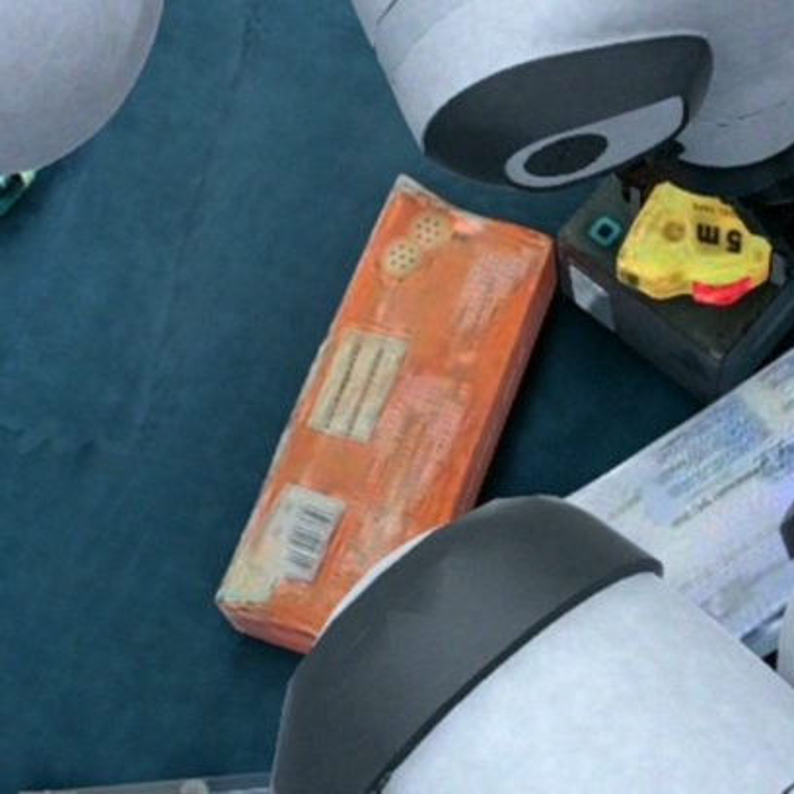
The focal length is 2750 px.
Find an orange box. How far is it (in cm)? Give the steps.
Location: (394, 434)
Endpoints: (300, 651), (486, 218)
Size in the image = √((486 − 300)² + (651 − 218)²) = 471 px
True size ≈ 22.6 cm
Distance from the camera = focal length × true size / size in the image = 2750 × 22.6 / 471 = 132.0 cm
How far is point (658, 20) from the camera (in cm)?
97.9
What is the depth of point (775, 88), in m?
1.060
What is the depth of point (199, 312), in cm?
136.5
